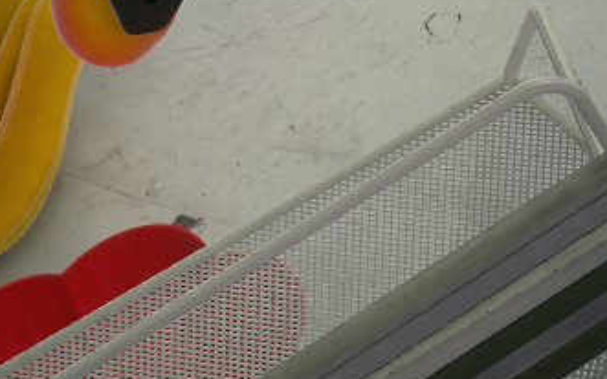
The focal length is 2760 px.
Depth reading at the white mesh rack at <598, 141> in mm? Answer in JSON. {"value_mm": 681}
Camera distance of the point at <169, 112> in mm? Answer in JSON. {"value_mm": 1433}
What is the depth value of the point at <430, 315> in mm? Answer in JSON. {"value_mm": 679}
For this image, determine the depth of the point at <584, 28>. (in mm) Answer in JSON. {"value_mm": 1324}
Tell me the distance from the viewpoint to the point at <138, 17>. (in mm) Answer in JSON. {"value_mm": 934}
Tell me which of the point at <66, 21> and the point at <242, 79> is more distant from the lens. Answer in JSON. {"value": "point at <242, 79>"}
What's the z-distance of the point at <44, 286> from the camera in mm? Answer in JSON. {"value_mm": 1316}
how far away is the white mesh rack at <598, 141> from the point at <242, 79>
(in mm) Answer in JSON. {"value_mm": 749}
